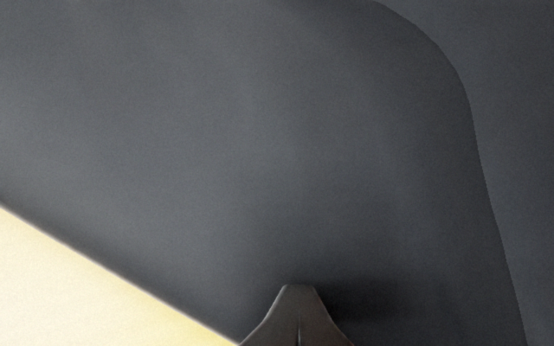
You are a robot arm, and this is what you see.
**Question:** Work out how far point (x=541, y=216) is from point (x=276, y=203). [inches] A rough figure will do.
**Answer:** Approximately 3 inches.

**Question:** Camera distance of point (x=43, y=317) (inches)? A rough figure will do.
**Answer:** Approximately 5 inches.

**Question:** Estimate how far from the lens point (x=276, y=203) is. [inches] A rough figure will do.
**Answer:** Approximately 4 inches.

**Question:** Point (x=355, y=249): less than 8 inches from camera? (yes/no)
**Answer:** Yes.

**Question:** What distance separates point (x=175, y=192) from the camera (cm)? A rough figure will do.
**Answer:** Approximately 10 centimeters.

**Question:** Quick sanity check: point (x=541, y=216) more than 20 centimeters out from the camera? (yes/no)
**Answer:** No.

